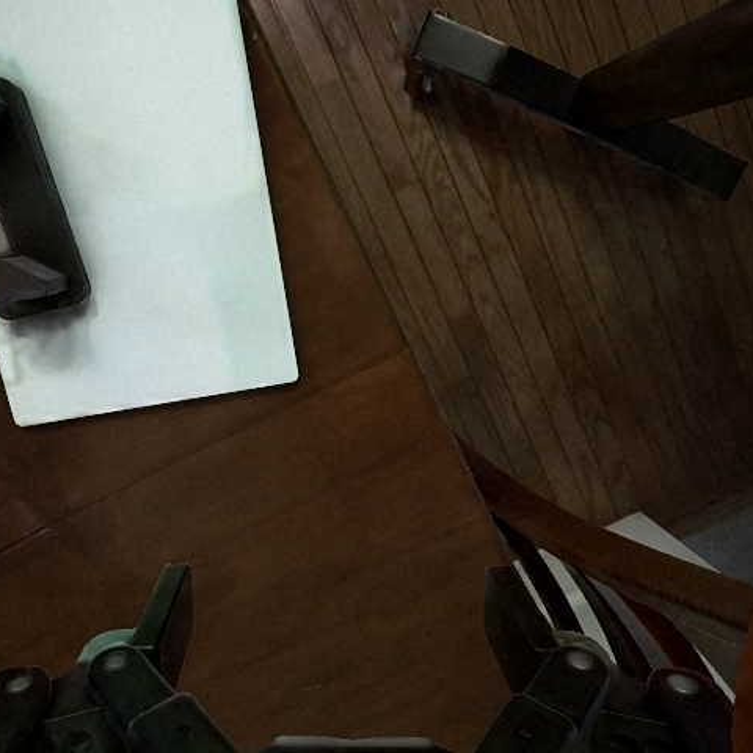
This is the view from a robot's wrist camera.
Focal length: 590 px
In the photo, pixel x=267, y=512 is found to the left of the gripper.
The lateral move that lines the hand up with the white board at x=82, y=284 is 153 millimetres left.
Ignoring sideways offset, pixel x=267, y=512 is ahead of the fingertips along the approach axis by 241 millimetres.
Relative to the camera, the white board at x=82, y=284 sits at a depth of 378 millimetres.
I can touch pixel x=93, y=68 with my fingertips by moving 140 millimetres left, 204 millimetres up and 228 millimetres forward.
